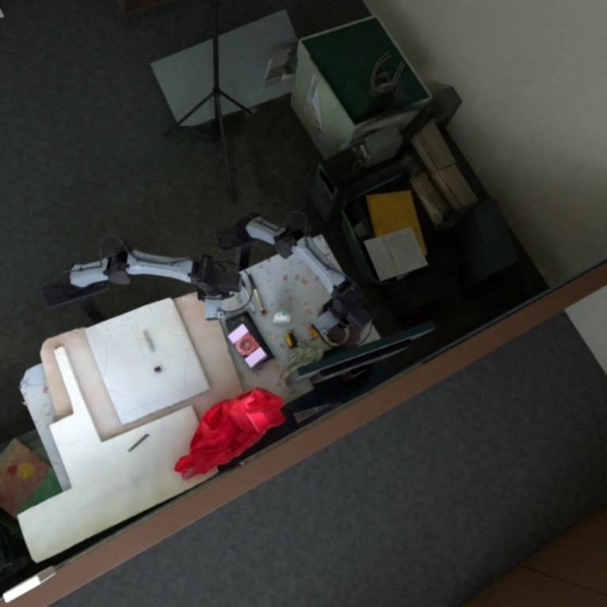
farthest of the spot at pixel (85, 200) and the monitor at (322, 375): the spot at pixel (85, 200)
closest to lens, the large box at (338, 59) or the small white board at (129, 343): the small white board
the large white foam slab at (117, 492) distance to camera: 1.66 metres
